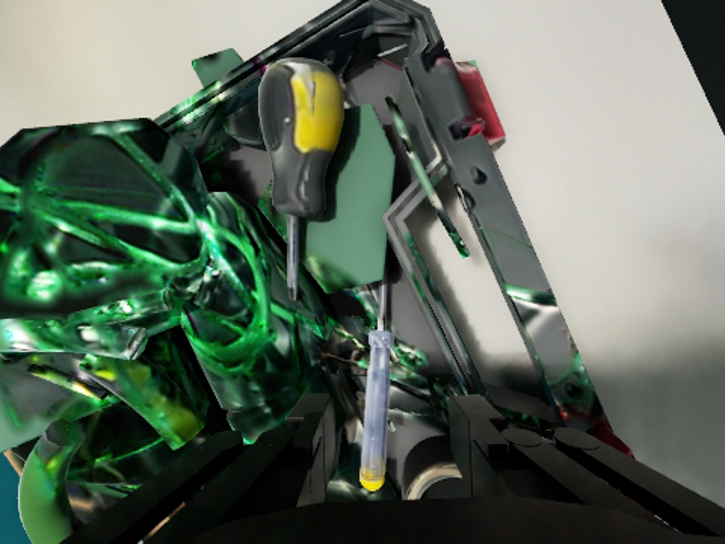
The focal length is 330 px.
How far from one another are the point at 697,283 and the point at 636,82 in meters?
0.12

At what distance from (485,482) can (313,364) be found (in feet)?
0.33

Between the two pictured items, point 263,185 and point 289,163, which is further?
point 263,185

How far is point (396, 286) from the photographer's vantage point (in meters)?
0.18

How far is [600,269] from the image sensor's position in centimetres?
18.4

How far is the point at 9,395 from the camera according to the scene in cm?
13.7

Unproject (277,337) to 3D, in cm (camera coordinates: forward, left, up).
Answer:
(14.3, 3.6, -2.9)

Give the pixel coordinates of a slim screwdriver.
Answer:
(382, 345)

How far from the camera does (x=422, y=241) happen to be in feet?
0.61

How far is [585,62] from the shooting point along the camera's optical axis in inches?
6.84

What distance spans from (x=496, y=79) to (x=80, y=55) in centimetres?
22.9

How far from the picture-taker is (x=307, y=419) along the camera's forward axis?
0.236 feet

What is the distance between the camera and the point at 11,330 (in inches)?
4.55

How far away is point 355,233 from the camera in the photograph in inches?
6.01

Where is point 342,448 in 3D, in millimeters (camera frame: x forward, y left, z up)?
(182, 11, -98)

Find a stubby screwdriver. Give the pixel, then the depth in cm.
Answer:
(301, 103), 11.9 cm

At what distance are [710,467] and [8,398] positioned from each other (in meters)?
0.37

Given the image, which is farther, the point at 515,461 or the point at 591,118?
the point at 591,118

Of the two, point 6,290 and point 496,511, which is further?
point 6,290
